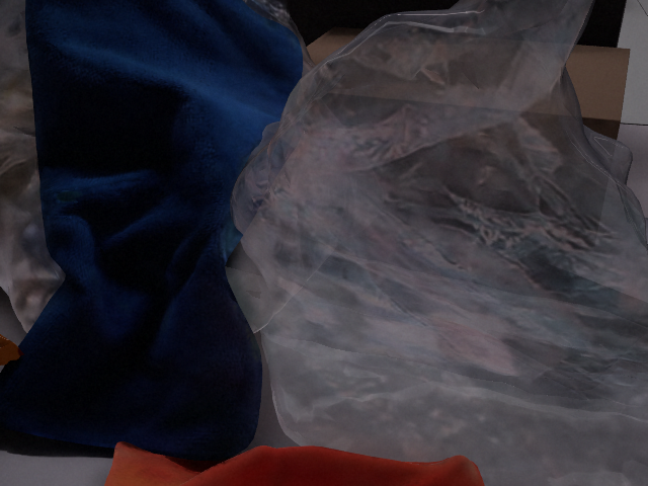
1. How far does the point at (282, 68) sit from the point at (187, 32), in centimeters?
About 8.2 cm.
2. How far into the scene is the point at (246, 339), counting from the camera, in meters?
About 0.354 m.
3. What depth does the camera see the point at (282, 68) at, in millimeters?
About 484 mm.
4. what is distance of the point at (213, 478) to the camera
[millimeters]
About 303 mm.
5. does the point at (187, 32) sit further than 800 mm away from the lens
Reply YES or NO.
NO.
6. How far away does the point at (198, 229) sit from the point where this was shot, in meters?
About 0.370 m.
